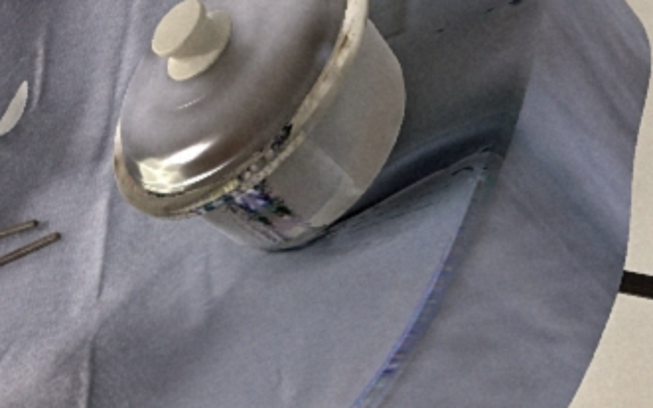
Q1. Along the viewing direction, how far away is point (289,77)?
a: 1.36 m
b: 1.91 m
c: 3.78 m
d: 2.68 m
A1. a

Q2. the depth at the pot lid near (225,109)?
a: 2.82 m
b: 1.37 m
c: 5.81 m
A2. b

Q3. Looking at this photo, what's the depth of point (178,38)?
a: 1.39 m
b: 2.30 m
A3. a

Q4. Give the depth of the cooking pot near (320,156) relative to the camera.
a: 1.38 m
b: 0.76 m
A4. a

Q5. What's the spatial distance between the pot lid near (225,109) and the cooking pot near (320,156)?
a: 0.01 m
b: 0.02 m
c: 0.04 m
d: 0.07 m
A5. d

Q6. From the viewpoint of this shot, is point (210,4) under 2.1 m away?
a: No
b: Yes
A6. b

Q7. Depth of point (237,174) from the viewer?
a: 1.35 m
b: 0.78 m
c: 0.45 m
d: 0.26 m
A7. a

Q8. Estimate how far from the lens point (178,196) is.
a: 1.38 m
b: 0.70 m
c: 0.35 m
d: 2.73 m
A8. a

